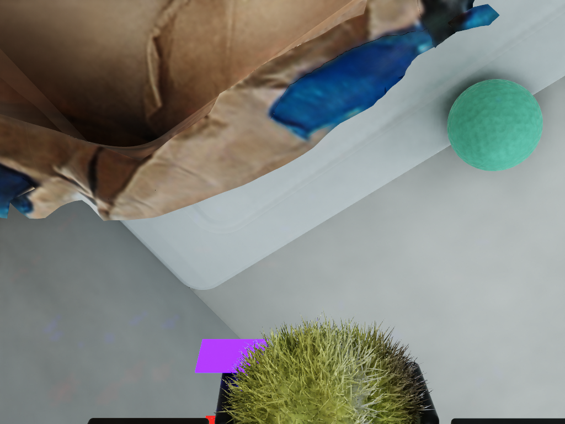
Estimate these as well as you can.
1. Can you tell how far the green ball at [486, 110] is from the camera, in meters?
0.29 meters, roughly.
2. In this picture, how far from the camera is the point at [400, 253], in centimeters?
Approximately 38 centimeters.
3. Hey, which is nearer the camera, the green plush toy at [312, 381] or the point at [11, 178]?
The green plush toy at [312, 381].
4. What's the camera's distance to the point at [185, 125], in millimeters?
Maybe 303 millimeters.
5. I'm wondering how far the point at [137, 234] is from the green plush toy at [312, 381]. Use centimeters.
23 centimeters or so.
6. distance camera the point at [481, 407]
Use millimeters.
Around 439 millimeters.
